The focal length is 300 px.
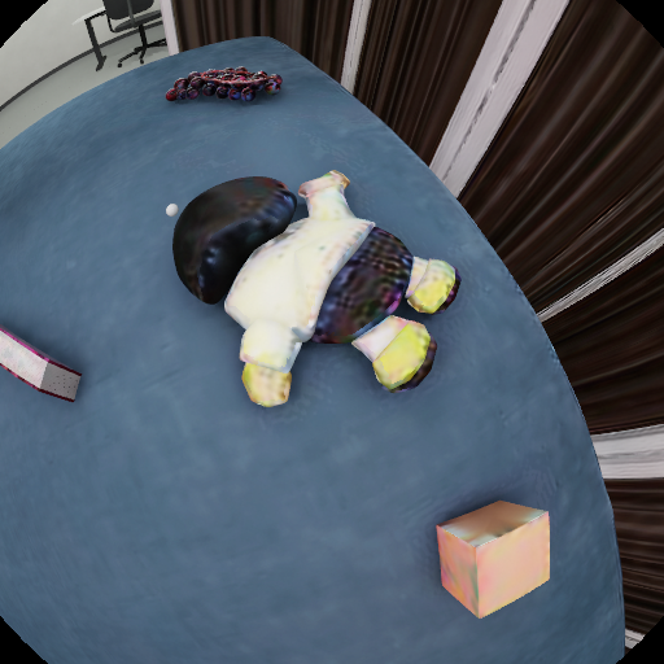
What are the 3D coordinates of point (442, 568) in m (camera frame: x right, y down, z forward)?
(0.071, 0.152, 0.142)

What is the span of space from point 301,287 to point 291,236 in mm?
38

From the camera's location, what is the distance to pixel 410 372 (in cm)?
15.4

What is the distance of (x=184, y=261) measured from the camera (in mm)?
151

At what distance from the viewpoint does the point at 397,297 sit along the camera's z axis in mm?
167

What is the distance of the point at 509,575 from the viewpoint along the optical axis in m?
0.103

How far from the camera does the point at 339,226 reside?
0.577ft

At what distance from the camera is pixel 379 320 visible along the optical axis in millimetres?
164

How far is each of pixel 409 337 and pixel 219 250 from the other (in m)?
0.112

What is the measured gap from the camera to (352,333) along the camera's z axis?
164 mm

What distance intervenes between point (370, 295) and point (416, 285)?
3.6 centimetres

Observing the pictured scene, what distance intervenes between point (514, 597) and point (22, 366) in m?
0.334

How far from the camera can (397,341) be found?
0.517ft

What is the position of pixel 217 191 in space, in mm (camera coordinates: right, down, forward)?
(-67, -82, 154)

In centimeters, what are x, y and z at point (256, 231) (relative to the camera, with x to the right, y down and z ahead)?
(-4.1, -5.4, 15.1)

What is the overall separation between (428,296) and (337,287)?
0.177 ft

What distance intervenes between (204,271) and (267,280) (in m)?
0.035

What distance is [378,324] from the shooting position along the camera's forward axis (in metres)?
0.166
